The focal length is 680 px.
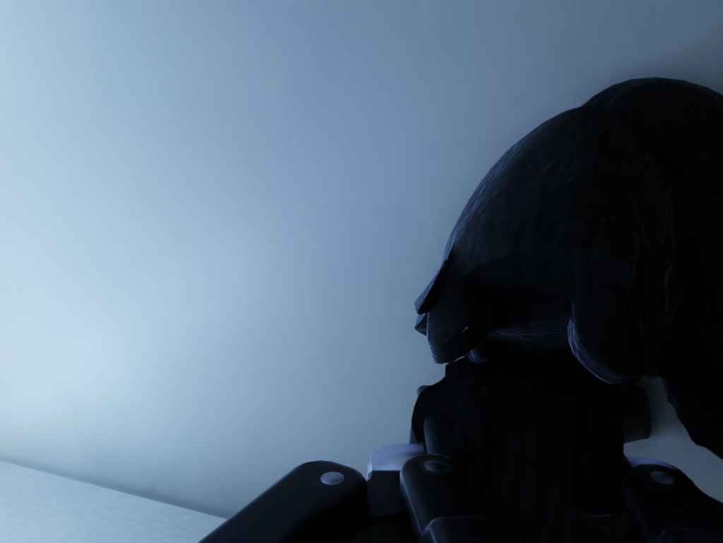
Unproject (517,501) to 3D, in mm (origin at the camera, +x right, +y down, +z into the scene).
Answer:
(27, 40, 120)

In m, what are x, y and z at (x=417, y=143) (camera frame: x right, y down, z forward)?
(0.017, -0.038, 0.204)

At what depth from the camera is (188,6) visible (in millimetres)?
216

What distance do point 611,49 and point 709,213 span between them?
68 millimetres

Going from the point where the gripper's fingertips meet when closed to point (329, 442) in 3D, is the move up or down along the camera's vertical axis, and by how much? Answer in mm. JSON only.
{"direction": "down", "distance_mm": 25}

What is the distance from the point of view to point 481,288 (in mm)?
125

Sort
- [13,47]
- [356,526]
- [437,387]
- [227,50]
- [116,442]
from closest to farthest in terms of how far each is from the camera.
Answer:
[356,526], [437,387], [227,50], [13,47], [116,442]

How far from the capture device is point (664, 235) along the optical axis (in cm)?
12.1

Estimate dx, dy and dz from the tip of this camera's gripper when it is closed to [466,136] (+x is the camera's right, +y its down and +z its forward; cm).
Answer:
(-0.3, -7.8, 3.1)

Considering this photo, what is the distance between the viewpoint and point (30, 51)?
9.52 inches

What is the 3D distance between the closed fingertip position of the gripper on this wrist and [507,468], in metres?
0.039

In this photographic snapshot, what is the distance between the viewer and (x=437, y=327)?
0.123 meters

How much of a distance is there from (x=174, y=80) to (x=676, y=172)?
16.1 cm

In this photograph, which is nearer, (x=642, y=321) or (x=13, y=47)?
(x=642, y=321)

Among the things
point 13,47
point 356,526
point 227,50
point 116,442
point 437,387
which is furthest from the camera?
point 116,442

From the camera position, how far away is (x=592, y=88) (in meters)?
0.183

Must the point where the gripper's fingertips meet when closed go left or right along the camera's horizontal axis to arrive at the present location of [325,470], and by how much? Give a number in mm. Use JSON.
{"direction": "left", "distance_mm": 40}

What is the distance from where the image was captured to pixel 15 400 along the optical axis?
30.3 cm

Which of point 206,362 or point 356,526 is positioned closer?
point 356,526

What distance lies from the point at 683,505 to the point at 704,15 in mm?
122

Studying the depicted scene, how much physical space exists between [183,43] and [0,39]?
0.077 meters

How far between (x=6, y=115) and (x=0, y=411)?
0.136m

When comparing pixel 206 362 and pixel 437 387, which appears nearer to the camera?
pixel 437 387

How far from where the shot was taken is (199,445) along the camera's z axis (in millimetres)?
273

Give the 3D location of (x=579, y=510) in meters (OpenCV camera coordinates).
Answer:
(0.037, 0.041, 0.117)

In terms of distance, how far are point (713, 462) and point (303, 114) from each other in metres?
0.163

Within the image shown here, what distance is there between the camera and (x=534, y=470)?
0.422ft
